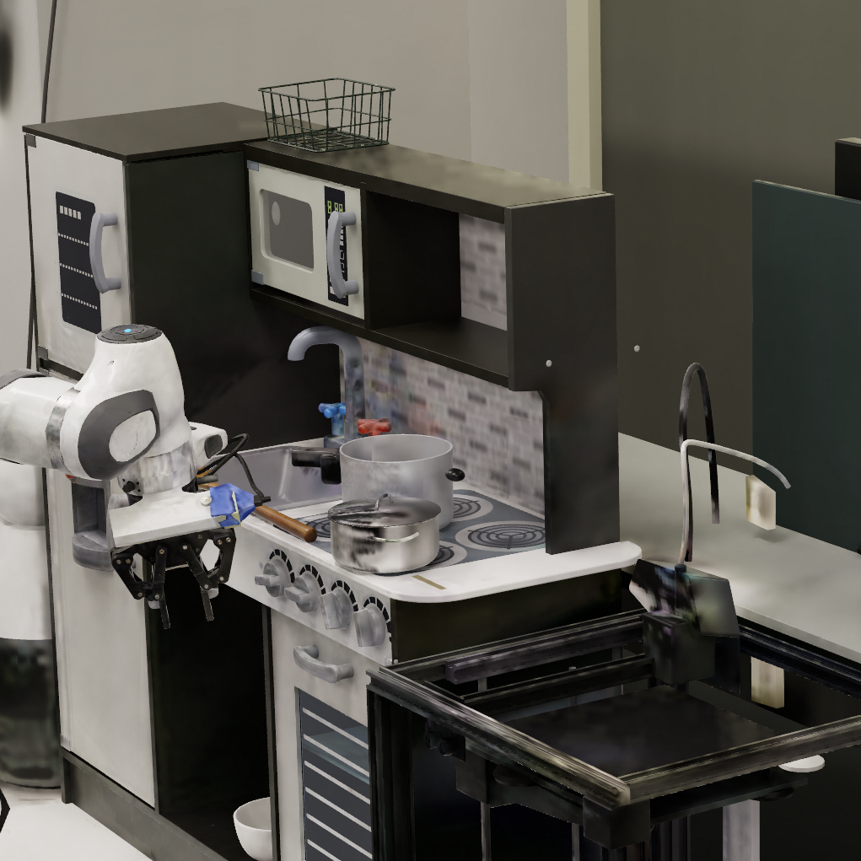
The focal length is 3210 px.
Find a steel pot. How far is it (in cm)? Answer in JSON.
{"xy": [396, 555], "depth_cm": 334.5}
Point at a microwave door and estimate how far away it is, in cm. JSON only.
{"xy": [318, 243], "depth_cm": 368.6}
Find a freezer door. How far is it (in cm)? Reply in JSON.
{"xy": [75, 229], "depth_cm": 390.1}
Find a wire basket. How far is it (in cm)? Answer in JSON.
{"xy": [354, 137], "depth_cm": 370.6}
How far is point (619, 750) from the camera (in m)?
3.075
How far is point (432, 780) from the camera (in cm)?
338.5
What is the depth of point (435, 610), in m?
3.346
